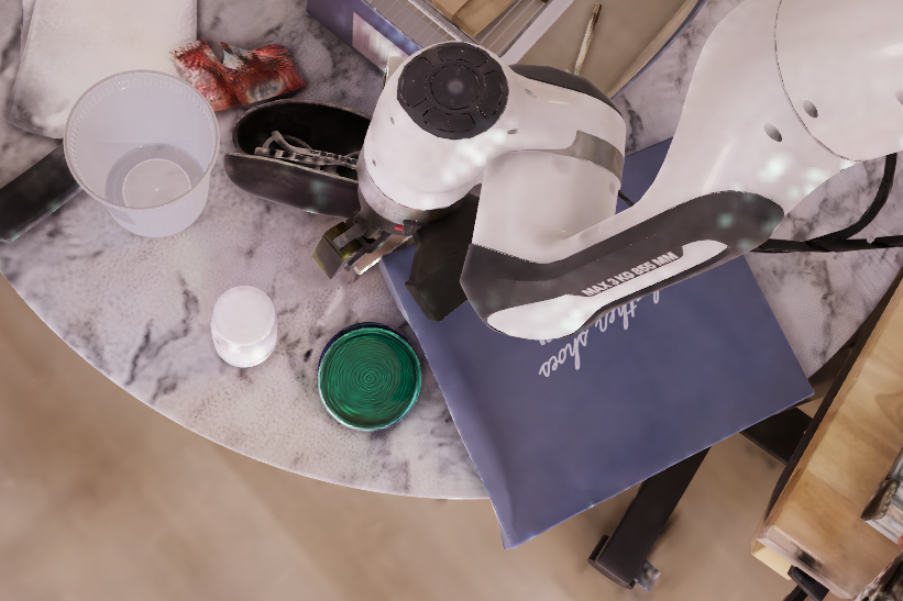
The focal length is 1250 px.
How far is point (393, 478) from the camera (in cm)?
106.8
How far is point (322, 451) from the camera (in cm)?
106.3
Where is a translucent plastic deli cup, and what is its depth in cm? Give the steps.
Location: (158, 123)
Opposite edges: (87, 89), (205, 202)
Apparent span = √((205 − 87)² + (202 − 89)²) = 163 px
True span ≈ 13.7 cm
Depth = focal length × true span ÷ apparent span = 1250 × 13.7 ÷ 163 = 105.1 cm
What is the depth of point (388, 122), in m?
0.819
